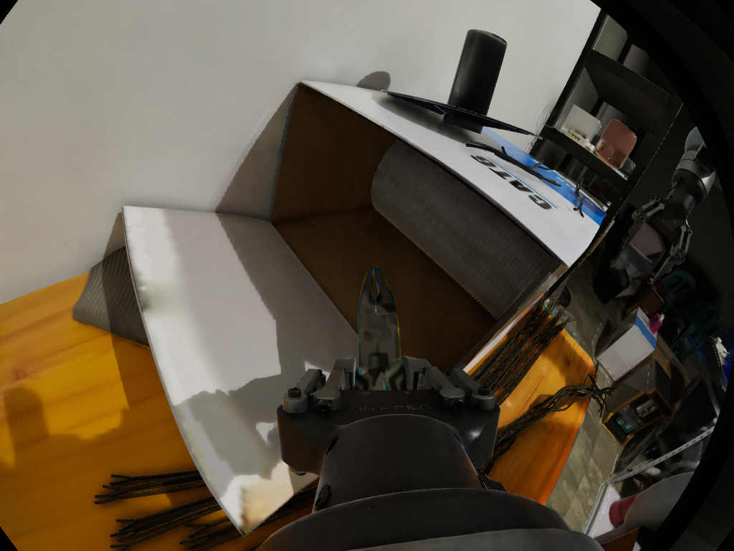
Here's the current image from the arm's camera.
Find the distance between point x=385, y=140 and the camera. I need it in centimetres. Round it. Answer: I'd estimate 51 cm.
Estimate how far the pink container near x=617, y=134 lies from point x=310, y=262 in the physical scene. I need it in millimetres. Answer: That's roughly 1176 mm.
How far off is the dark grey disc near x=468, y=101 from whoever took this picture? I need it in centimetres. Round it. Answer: Approximately 34 cm.
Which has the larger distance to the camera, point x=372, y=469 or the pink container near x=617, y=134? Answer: That's the pink container near x=617, y=134.
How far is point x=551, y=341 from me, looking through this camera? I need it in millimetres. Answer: Point x=551, y=341 sits about 494 mm away.
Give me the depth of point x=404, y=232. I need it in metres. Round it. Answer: It's about 0.52 m away.
